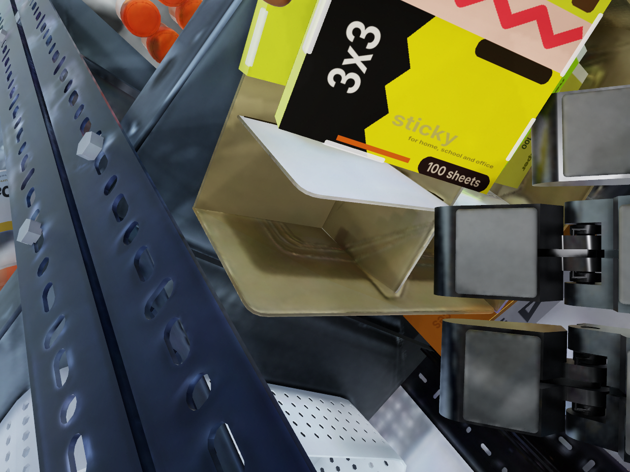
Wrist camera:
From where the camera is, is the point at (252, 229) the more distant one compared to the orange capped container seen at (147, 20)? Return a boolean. False
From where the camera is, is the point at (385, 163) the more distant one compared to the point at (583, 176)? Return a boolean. True
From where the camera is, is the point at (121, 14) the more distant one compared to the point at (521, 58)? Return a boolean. True
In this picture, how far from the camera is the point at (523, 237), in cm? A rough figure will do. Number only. 14
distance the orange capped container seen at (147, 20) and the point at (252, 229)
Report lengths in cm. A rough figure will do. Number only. 28
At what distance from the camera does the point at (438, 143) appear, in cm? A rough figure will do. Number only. 16
